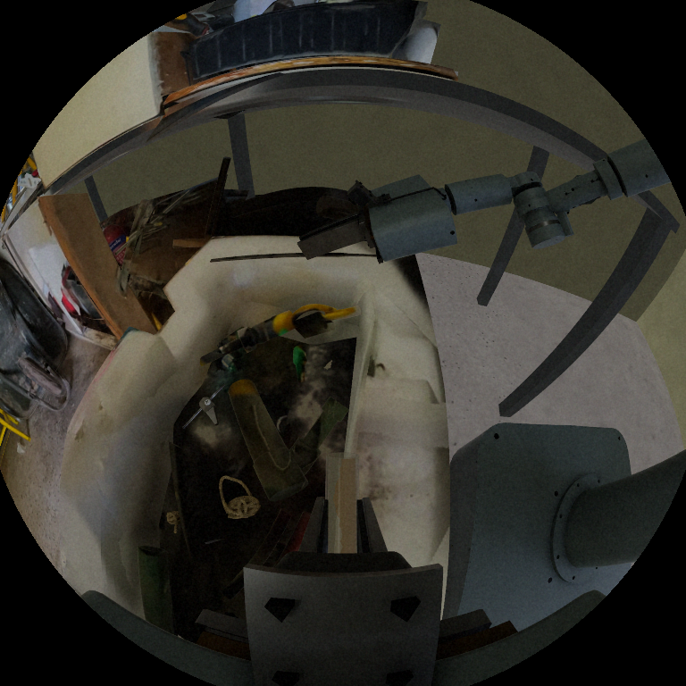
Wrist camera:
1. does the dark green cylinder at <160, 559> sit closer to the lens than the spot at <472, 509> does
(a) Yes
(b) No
a
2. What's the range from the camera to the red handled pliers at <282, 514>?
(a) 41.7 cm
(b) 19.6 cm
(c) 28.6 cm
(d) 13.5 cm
b
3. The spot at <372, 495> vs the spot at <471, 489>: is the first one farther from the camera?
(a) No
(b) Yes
a
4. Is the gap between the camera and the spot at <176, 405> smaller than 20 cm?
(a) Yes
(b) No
b
